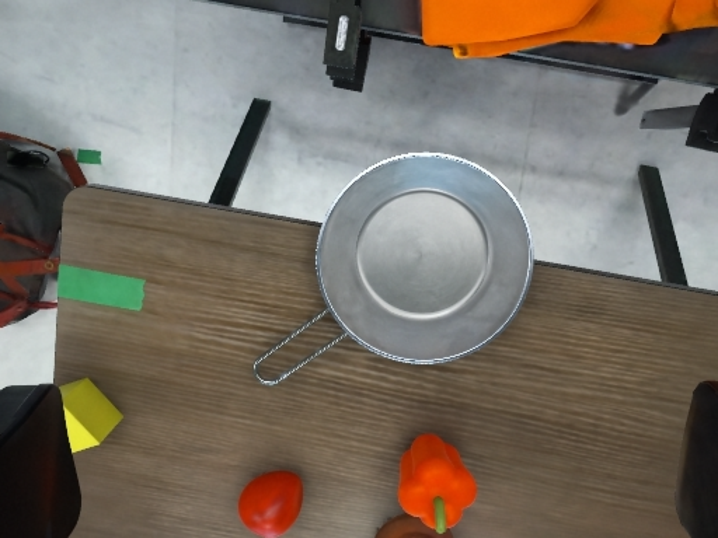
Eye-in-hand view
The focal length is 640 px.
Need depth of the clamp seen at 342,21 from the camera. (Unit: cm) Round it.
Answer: about 35cm
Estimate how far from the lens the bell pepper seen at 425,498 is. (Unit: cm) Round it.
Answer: about 41cm
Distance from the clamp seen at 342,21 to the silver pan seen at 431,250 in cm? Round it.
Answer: about 16cm
